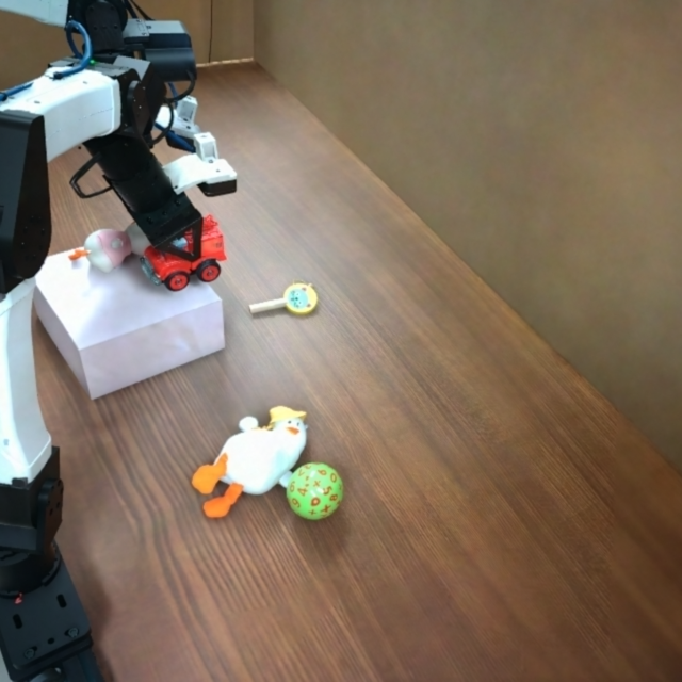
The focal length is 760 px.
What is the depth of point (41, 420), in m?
0.70
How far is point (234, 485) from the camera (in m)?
0.89
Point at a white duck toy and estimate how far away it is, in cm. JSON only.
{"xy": [256, 469], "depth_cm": 88.4}
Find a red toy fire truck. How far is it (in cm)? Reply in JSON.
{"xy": [211, 248], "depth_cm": 98.4}
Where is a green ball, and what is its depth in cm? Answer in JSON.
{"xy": [322, 494], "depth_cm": 87.5}
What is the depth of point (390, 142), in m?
1.39
